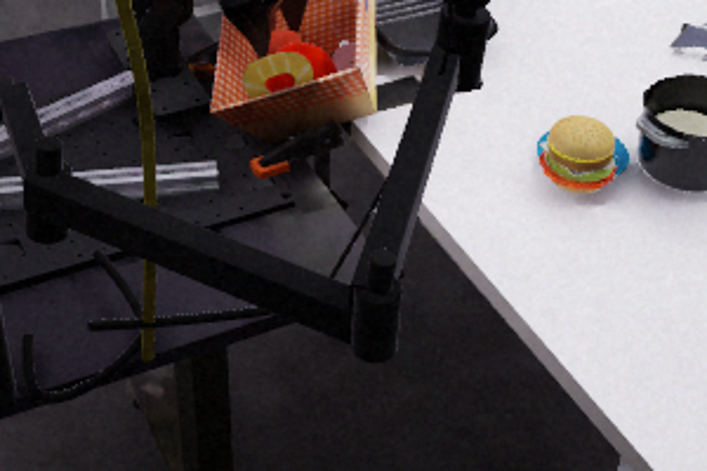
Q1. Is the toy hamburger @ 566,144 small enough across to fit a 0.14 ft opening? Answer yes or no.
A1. no

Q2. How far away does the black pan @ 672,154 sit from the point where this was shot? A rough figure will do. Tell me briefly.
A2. Its depth is about 4 ft.

